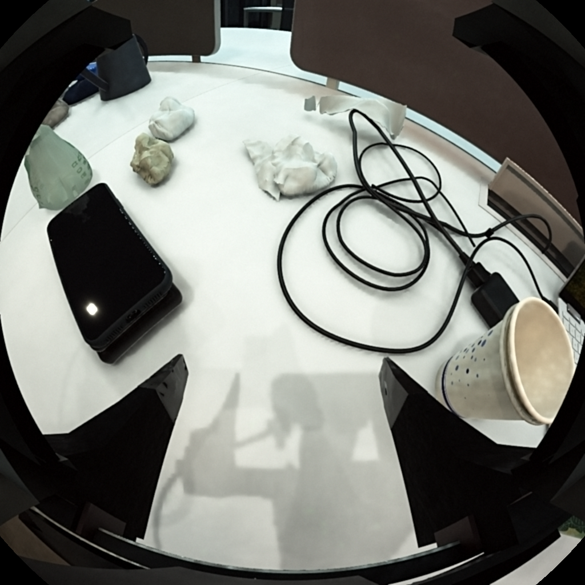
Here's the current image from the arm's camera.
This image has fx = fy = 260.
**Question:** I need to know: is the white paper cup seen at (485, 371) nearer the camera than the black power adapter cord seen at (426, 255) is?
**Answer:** Yes

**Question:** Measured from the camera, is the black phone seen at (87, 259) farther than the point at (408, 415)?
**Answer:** Yes

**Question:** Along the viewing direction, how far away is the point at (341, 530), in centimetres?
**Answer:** 12.7

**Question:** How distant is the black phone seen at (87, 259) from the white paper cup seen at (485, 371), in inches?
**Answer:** 11.3

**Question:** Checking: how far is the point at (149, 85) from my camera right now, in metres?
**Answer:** 0.426

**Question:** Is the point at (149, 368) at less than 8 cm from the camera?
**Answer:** No

